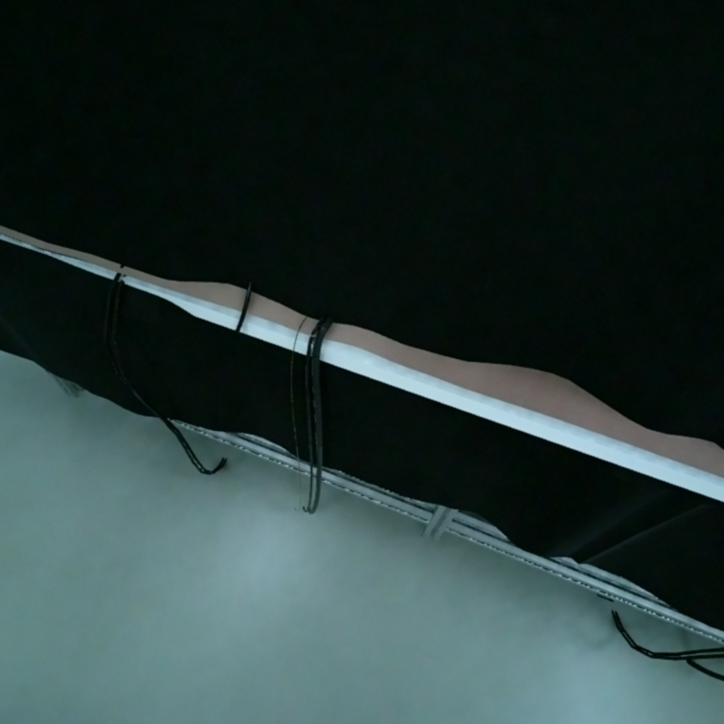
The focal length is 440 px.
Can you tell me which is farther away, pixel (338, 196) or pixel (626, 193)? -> Pixel (338, 196).
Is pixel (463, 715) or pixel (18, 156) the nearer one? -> Pixel (18, 156).
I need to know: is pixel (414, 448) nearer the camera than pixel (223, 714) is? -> Yes.
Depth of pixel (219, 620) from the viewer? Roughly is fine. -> Roughly 0.98 m.
